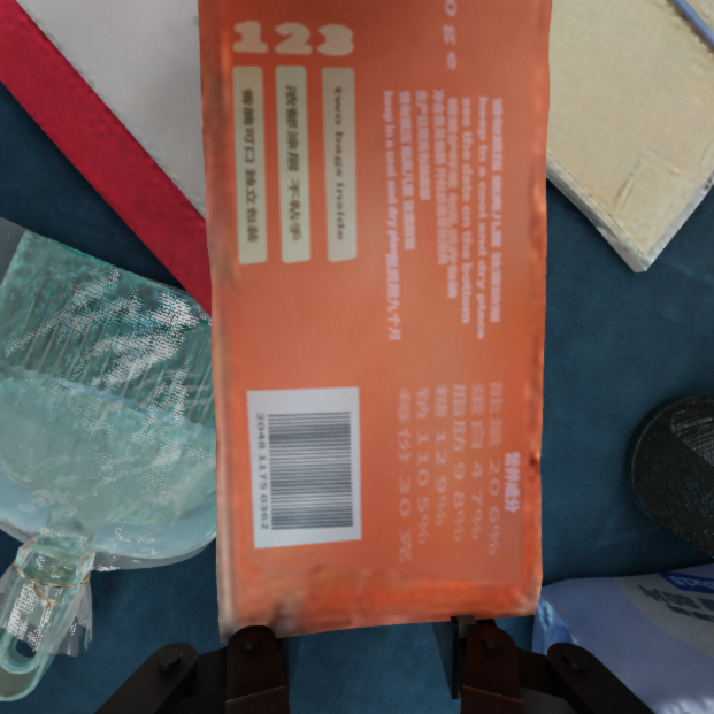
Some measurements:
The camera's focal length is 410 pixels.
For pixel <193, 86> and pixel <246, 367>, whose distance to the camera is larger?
pixel <193, 86>
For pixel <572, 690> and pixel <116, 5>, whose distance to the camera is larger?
pixel <116, 5>
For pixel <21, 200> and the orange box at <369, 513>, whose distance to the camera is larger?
pixel <21, 200>
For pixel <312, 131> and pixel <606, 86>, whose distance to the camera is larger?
pixel <606, 86>
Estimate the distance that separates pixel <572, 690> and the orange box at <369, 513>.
5.8 cm
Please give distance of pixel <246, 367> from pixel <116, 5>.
19.7 cm
